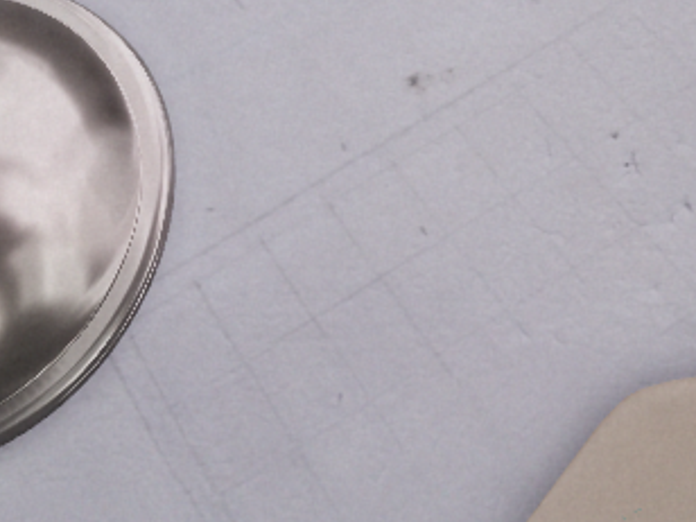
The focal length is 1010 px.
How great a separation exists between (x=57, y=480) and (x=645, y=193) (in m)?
0.158

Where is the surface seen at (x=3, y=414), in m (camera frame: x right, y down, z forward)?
(-0.082, 0.036, 0.236)

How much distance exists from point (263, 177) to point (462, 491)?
0.305 ft

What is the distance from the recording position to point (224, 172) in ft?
0.863

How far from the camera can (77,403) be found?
9.40 inches

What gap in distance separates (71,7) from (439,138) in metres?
0.113

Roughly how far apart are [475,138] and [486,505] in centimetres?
9.3

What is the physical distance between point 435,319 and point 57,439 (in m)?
0.094

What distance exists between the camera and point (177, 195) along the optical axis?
261 mm

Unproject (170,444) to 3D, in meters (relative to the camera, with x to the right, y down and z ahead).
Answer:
(-0.041, 0.042, 0.234)

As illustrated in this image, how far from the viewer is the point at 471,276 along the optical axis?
0.249 metres

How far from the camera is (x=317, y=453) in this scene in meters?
0.233

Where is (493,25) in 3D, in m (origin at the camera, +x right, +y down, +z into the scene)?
(0.040, -0.065, 0.279)

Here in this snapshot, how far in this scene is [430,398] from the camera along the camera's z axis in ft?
0.778

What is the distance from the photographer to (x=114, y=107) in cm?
26.8

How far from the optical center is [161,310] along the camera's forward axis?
248 millimetres

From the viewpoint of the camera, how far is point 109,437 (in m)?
0.235

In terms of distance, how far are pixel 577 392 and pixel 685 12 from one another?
0.368 feet
